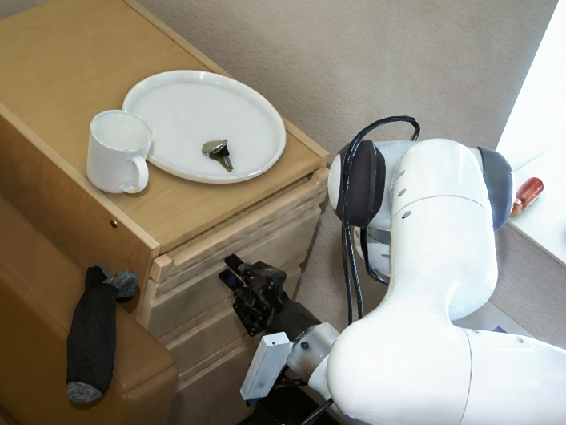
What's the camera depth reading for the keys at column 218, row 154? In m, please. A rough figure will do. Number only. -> 2.3
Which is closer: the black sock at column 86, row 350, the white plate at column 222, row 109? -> black sock
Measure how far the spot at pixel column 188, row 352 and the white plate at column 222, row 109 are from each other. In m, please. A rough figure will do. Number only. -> 0.4
